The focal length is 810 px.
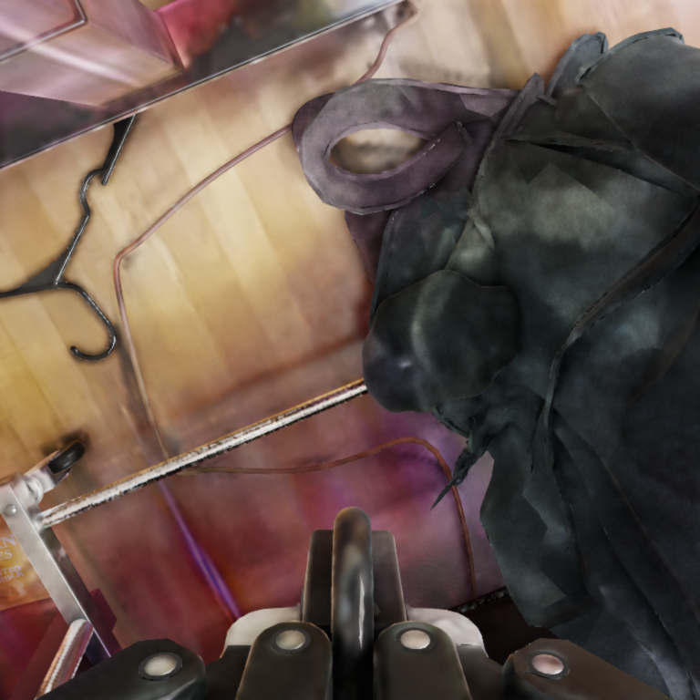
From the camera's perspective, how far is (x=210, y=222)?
0.889 meters

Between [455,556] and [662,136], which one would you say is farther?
[455,556]

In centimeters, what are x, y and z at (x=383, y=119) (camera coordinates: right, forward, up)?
(3.4, 82.1, 23.3)

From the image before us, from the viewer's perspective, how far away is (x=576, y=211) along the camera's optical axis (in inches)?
28.39

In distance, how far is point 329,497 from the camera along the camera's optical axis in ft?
3.213

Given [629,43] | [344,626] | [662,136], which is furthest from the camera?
[629,43]

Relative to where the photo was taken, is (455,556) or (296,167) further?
(455,556)

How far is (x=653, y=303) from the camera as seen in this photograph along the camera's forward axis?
2.144ft

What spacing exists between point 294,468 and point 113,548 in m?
0.245

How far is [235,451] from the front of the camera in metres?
0.959

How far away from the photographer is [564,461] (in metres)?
0.765

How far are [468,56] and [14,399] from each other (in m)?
0.634

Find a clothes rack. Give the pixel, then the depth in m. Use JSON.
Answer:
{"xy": [53, 559], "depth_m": 0.851}

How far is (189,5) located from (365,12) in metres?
0.156

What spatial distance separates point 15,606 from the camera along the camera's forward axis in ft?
3.286

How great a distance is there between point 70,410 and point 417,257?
1.445 ft

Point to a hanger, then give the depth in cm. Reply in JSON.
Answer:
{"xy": [121, 131], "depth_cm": 85.7}

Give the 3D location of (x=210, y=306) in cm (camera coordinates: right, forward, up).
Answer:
(-15.8, 91.3, 4.9)

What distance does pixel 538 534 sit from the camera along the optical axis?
2.287 feet
